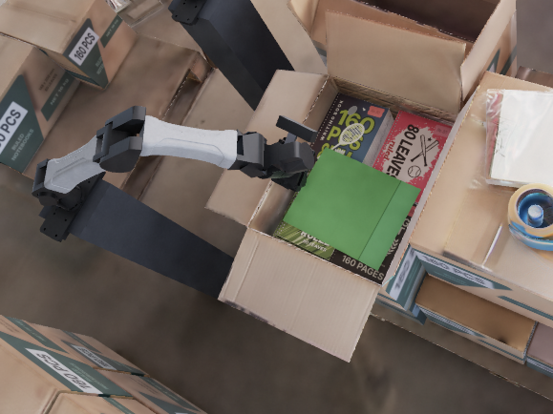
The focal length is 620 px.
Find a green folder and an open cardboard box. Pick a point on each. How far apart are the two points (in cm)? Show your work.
Green folder: pixel (363, 212), depth: about 141.8 cm
Open cardboard box: pixel (278, 300), depth: about 134.6 cm
Offset across the image: about 26.3 cm
Depth offset = 141.8 - 134.6 = 7.2 cm
Total distance = sqrt(offset across the image^2 + depth offset^2) = sqrt(26.3^2 + 7.2^2) = 27.3 cm
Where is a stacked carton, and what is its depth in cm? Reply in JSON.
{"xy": [105, 361], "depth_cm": 182.9}
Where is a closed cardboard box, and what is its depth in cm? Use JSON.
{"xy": [67, 32], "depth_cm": 231.9}
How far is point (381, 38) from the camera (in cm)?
138.7
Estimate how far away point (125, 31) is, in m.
2.529
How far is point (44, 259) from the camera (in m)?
2.442
